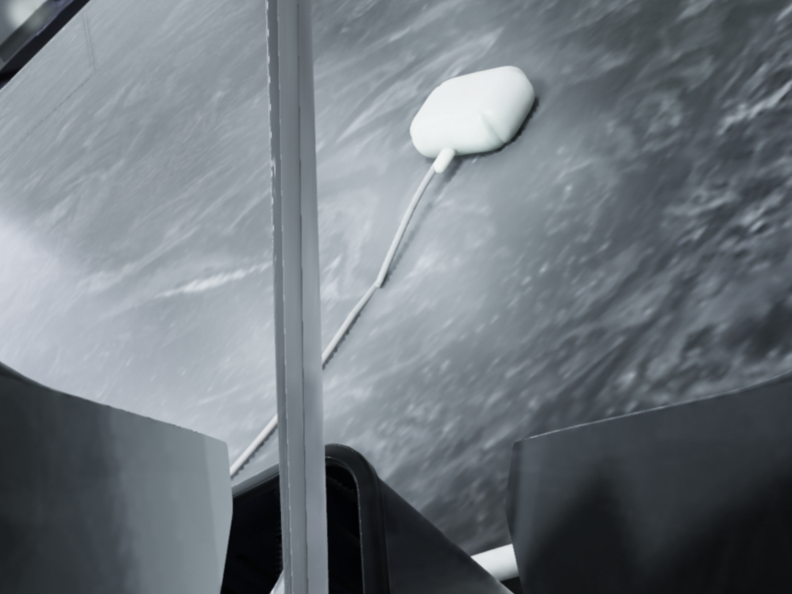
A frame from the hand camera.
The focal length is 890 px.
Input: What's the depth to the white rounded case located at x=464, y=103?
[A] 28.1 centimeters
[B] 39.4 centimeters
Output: [B]
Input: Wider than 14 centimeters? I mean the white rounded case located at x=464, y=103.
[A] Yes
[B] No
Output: [B]
